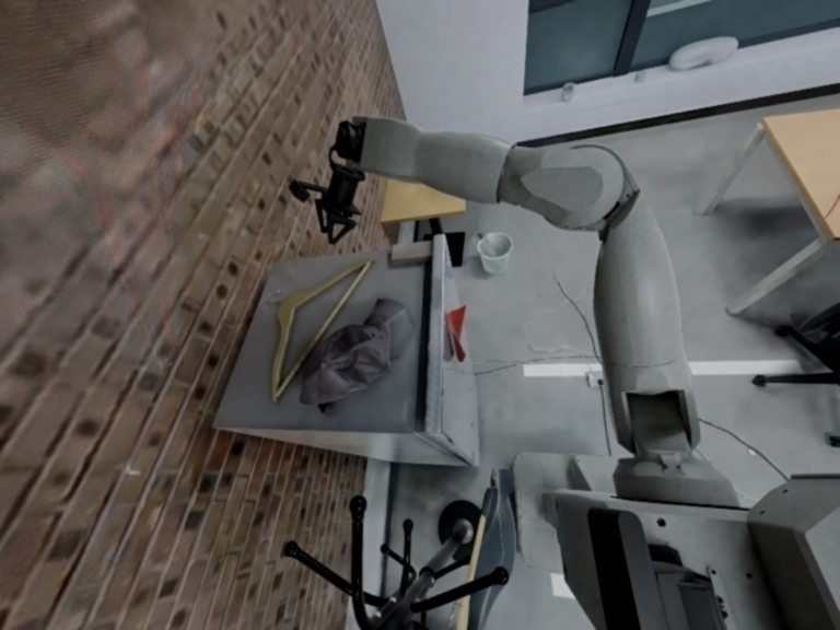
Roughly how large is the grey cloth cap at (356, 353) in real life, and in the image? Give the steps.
Real span: about 28.9 cm
Edge pixels: (299, 398), (408, 315)
Apparent span = sqrt((408 - 299)^2 + (398 - 315)^2) = 137 px
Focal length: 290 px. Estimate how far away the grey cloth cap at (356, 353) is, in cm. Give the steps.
Distance from the camera = focal length * real span / apparent span = 290 * 28.9 / 137 = 61.2 cm
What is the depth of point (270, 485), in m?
0.953
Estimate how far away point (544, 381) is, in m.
1.977
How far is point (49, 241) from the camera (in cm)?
49.9
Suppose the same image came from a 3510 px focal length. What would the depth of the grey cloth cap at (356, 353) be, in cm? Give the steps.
Distance from the camera = focal length * real span / apparent span = 3510 * 28.9 / 137 = 740.4 cm
